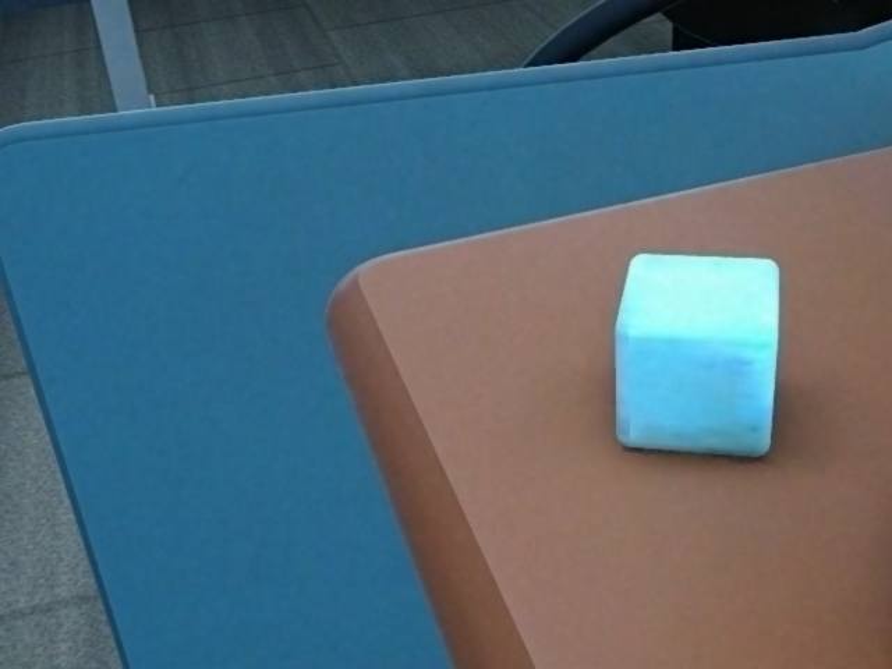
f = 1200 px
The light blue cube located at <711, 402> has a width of 0.025 m.
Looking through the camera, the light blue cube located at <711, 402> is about 0.192 m away.
